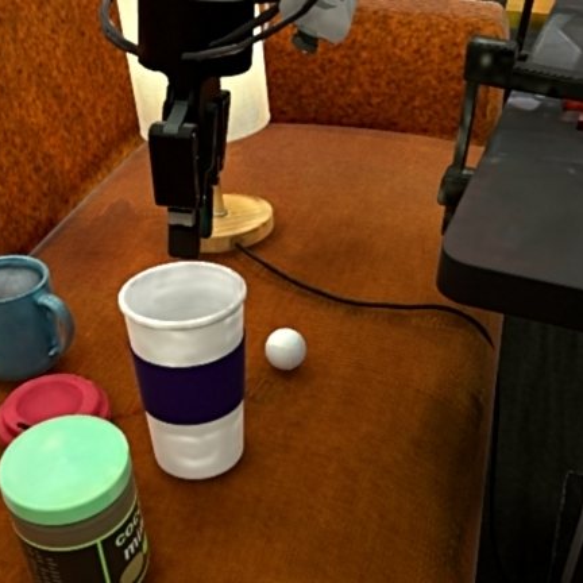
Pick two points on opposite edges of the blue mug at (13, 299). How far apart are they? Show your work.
Real size ≈ 11.4 cm
Opposite edges: (2, 256), (34, 376)
Size in pixels = √((34 - 2)² + (376 - 256)²) = 124 px
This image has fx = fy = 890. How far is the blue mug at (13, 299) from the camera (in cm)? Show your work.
Distance = focal length × real size / size in pixels = 890 × 11.4 / 124 = 81.8 cm
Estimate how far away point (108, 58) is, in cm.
128.7
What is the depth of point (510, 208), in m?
0.46
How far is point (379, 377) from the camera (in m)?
0.82
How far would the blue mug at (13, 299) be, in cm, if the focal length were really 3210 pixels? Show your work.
Distance = focal length × real size / size in pixels = 3210 × 11.4 / 124 = 295.1 cm
